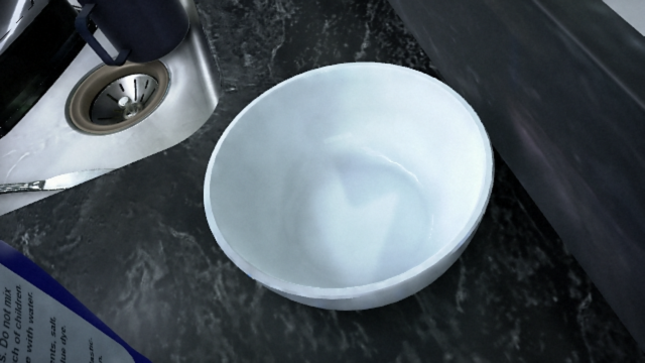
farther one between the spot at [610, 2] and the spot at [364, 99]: The spot at [364, 99]
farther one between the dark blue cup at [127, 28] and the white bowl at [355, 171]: The dark blue cup
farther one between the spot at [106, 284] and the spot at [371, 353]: The spot at [106, 284]
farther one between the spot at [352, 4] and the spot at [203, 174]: The spot at [352, 4]
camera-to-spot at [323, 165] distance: 277 mm
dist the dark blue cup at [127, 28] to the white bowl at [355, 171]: 392 mm
